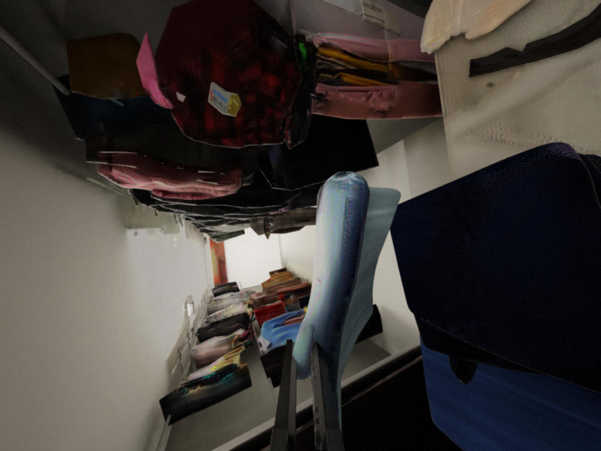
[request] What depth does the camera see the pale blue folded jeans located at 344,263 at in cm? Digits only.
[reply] 10.1
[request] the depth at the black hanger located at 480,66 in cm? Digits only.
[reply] 40.1
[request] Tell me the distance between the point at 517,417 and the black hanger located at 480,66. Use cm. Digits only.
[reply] 64.5
